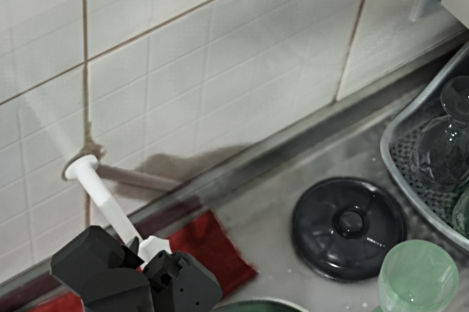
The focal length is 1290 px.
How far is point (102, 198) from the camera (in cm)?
131.5
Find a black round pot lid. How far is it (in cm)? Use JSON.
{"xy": [363, 229], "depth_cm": 157.5}
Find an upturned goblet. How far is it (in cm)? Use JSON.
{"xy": [456, 153], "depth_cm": 156.1}
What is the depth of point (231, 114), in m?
1.465
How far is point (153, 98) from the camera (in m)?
1.321
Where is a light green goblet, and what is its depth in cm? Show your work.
Pixel: (427, 277)
Endpoints: (377, 288), (445, 308)
Span in the image = √((445 − 377)² + (308 − 288)²) = 71 px
Actual span ≈ 7.6 cm
Distance = focal length × actual span / span in the image = 1290 × 7.6 / 71 = 138.1 cm
